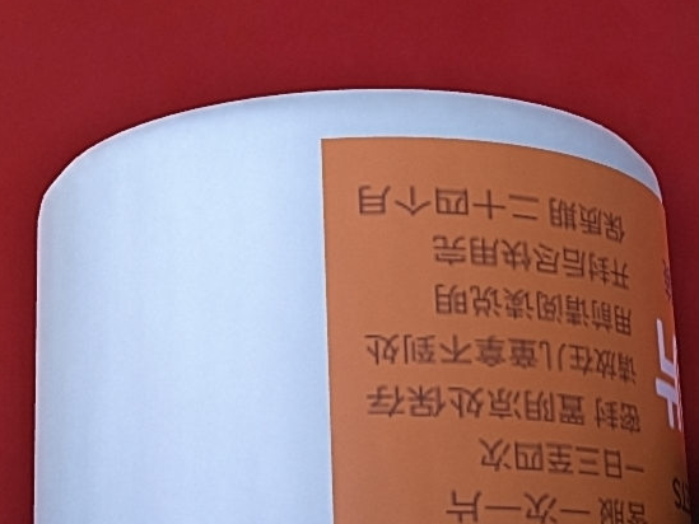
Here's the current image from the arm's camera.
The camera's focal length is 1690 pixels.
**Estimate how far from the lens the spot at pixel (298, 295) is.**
9.1 centimetres, roughly.

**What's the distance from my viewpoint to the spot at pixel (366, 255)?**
Roughly 9.2 centimetres from the viewpoint.

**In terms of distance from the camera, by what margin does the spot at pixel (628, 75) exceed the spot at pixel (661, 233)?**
Estimated 3.6 centimetres.

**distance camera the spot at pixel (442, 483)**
About 8.9 centimetres.

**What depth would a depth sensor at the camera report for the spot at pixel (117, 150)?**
About 9.9 centimetres.

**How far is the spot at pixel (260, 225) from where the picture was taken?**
About 9.3 centimetres.

